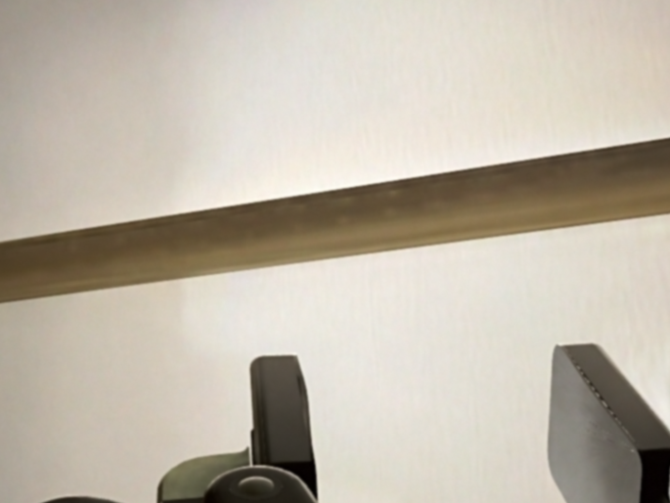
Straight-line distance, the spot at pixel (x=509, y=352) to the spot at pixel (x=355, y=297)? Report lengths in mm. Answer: approximately 52 millimetres
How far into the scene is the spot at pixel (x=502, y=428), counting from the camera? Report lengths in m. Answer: approximately 0.338 metres
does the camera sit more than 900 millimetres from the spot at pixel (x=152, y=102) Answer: no
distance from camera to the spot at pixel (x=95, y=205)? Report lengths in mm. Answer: approximately 396 millimetres
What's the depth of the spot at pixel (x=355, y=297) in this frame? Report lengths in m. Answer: approximately 0.360 metres
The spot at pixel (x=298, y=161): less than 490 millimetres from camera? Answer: yes
